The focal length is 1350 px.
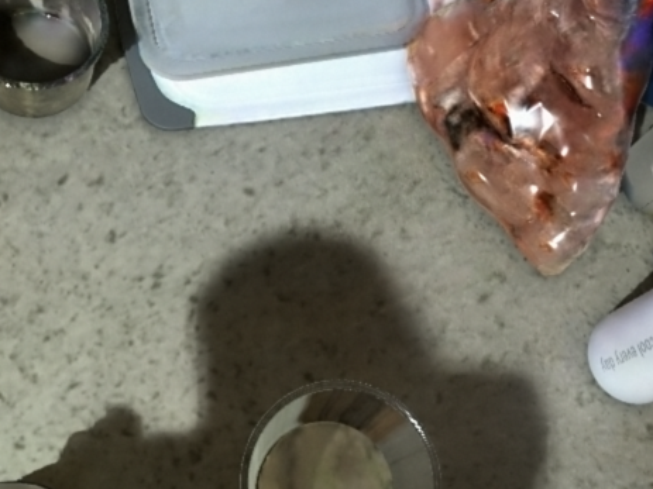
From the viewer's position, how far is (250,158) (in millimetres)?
1020

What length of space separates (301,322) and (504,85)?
0.230 metres

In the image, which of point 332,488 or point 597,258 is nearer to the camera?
point 332,488

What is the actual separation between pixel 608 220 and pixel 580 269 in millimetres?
48

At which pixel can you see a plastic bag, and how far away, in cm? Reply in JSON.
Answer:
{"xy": [552, 133], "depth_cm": 99.4}

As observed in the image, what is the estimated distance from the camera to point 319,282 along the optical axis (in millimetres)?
1004

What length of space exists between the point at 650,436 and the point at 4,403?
472 millimetres

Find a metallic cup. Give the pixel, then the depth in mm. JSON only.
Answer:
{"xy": [61, 16], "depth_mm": 1014}

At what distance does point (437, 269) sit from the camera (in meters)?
1.023

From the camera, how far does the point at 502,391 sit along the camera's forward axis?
100.7 centimetres

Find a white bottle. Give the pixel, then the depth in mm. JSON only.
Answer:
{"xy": [635, 345], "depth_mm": 942}

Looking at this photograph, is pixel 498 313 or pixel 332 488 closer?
pixel 332 488

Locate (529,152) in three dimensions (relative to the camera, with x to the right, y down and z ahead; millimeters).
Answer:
(151, -68, 1003)

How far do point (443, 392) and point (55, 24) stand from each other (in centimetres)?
40.1

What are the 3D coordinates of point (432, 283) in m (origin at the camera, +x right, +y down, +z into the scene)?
(0.079, 0.030, 1.020)

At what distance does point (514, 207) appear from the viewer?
39.79 inches

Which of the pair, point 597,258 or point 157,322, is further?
point 597,258

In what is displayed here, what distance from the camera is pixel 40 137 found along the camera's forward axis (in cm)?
99.4

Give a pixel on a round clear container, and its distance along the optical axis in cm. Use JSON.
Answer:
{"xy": [310, 444], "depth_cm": 95.1}

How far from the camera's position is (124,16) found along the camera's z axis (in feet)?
3.358

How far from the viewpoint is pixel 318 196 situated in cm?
102.1
